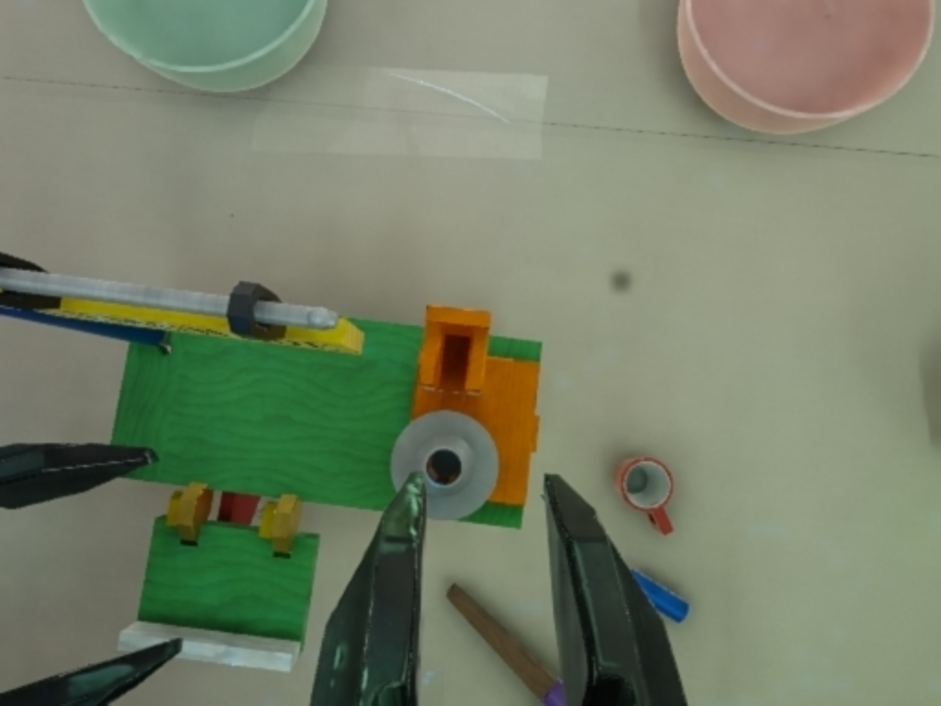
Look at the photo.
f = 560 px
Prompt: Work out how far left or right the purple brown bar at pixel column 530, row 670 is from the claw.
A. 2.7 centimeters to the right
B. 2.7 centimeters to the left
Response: A

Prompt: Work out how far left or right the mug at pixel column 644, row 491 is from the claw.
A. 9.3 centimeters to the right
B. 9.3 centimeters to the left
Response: A

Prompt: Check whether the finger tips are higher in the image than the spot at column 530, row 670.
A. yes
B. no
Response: A

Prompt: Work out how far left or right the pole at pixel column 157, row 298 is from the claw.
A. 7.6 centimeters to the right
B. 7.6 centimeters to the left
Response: B

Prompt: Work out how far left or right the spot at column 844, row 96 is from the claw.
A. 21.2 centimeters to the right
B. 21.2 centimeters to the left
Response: A

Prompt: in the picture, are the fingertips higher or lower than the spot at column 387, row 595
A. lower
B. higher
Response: B

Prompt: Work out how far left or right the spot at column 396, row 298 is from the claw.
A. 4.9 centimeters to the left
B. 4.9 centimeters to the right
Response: A

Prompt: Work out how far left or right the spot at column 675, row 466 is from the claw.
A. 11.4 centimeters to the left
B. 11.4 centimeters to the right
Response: B

